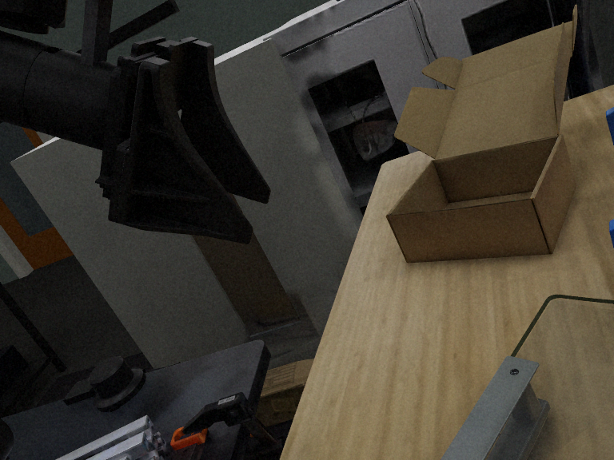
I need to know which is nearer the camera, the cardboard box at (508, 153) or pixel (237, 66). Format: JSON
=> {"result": "cardboard box at (508, 153)"}
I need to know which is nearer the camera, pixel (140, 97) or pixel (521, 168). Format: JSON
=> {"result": "pixel (140, 97)"}
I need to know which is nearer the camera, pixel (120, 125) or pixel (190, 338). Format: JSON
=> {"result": "pixel (120, 125)"}
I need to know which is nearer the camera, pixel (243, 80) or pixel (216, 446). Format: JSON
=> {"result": "pixel (216, 446)"}
